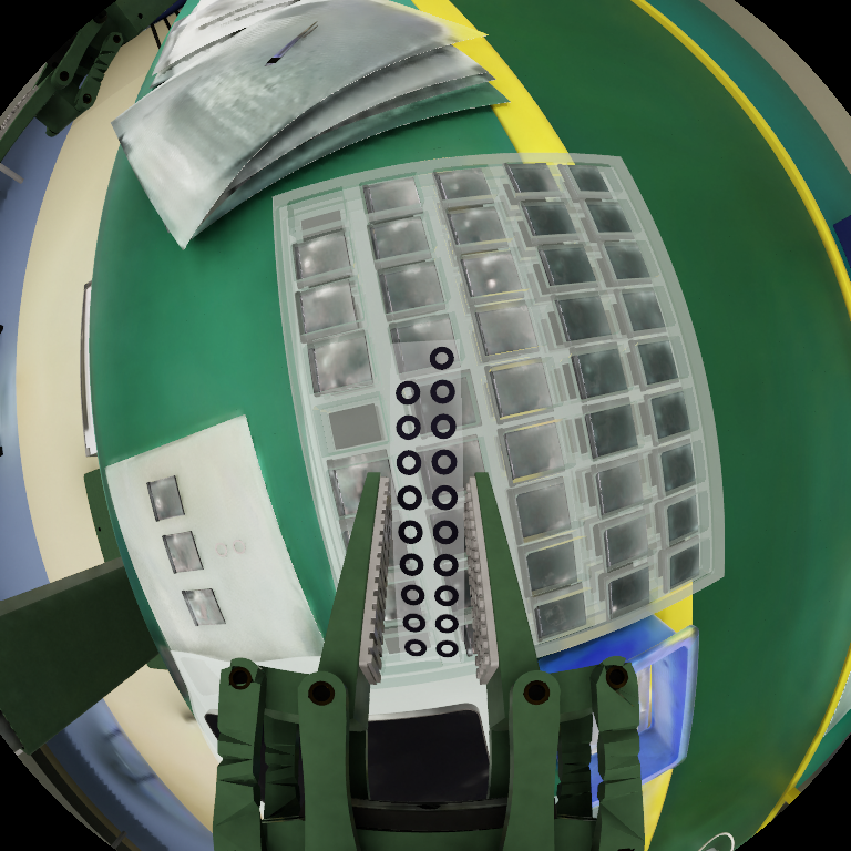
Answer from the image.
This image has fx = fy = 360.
<question>How far would my fingertips travel in a straight line to get to the small grey square plate @ (161, 493)?</question>
<answer>roughly 18.4 cm</answer>
<question>How far would my fingertips travel in a straight line to get to the silvery-grey flat package @ (225, 103)?</question>
<answer>roughly 29.2 cm</answer>
